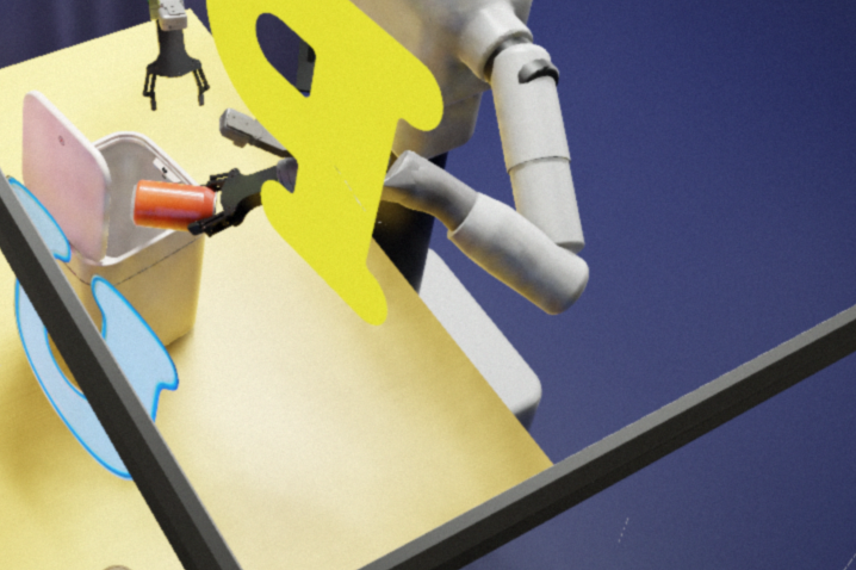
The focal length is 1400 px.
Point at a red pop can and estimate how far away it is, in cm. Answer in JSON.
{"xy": [162, 199], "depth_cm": 193.4}
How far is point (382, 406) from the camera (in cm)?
220.8
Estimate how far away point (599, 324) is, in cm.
331.4
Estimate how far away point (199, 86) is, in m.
2.329
